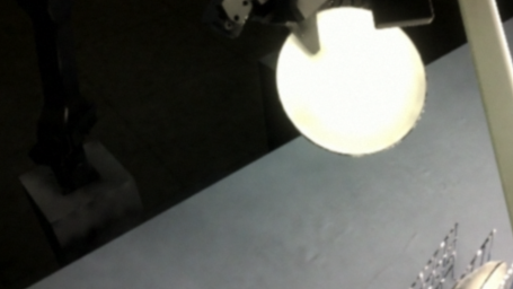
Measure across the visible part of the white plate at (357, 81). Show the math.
True span ~ 18.0 cm
Edges: (283, 43), (418, 120)
Span in the image = sqrt((418 - 283)**2 + (120 - 43)**2) = 155 px
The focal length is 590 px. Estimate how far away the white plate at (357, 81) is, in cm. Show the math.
Distance from the camera = focal length * true span / span in the image = 590 * 18.0 / 155 = 68.5 cm
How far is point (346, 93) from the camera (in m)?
0.700
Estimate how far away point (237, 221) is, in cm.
86.4
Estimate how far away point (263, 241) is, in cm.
83.2
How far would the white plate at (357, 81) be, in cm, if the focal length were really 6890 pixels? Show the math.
Distance from the camera = focal length * true span / span in the image = 6890 * 18.0 / 155 = 800.1 cm
